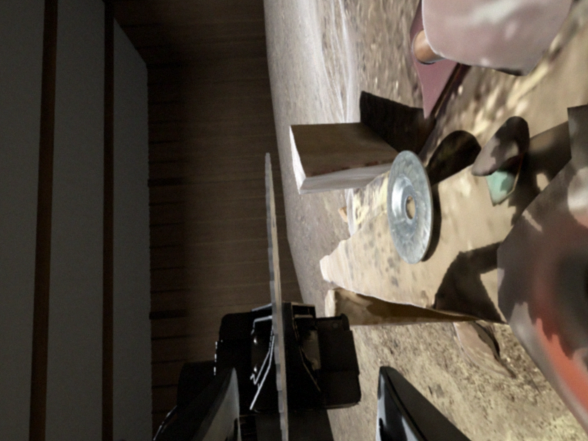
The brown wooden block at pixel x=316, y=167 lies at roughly 13.6 inches from the camera.
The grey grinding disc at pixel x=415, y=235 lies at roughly 10.3 inches from the camera.
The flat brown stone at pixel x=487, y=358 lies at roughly 35.0 inches from the camera.
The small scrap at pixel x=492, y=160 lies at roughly 6.5 inches from the camera.
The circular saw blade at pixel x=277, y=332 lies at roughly 3.6 inches from the camera.
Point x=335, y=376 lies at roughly 9.2 inches from the camera.
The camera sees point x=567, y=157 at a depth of 5.1 inches.
